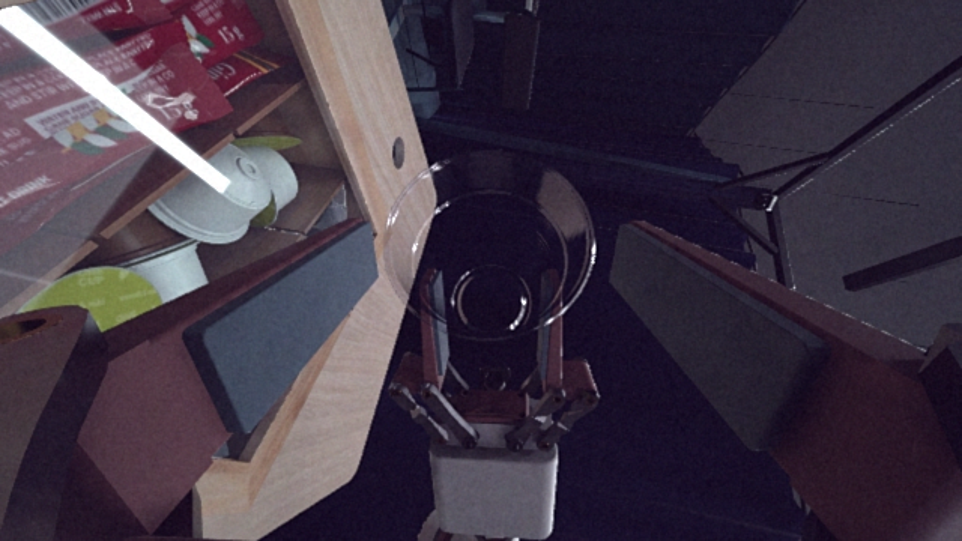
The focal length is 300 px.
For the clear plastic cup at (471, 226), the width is 6.8 cm.
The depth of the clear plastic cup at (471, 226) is 14.8 cm.
